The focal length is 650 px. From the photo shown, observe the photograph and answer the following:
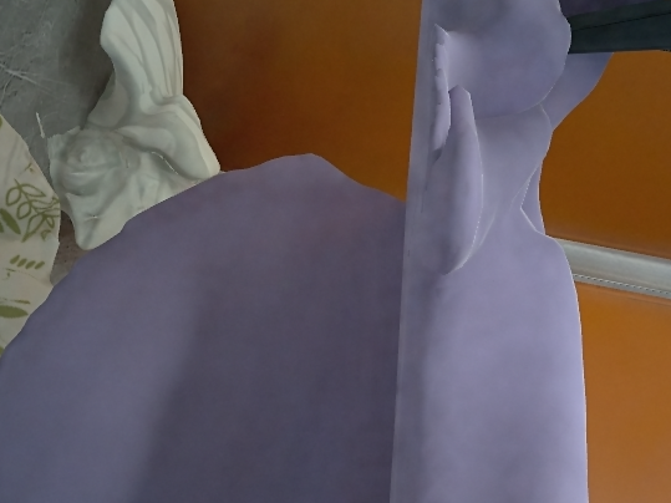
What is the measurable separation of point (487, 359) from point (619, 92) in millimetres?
645

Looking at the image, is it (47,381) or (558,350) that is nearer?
(558,350)

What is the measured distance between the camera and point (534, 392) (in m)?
0.11

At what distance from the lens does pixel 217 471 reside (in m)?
0.15

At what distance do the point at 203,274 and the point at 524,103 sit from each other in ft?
0.39

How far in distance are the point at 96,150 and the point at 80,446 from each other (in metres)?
0.45

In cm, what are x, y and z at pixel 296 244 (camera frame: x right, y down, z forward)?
(-1.1, -0.1, 21.0)

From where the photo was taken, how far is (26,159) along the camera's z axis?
1.257 feet

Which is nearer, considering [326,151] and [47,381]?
[47,381]

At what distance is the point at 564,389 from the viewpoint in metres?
0.11

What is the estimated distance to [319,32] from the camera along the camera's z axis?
27.87 inches

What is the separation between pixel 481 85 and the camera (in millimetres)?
102

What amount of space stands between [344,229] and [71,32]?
44.7 centimetres

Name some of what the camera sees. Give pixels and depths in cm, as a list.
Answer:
- white cloth [97,168]: 57.2 cm

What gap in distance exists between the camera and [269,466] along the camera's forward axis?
15.6 centimetres

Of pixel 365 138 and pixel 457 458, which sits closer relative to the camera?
pixel 457 458

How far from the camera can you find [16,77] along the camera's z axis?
1.672 ft

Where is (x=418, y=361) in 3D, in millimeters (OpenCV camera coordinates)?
(16, 20, 118)
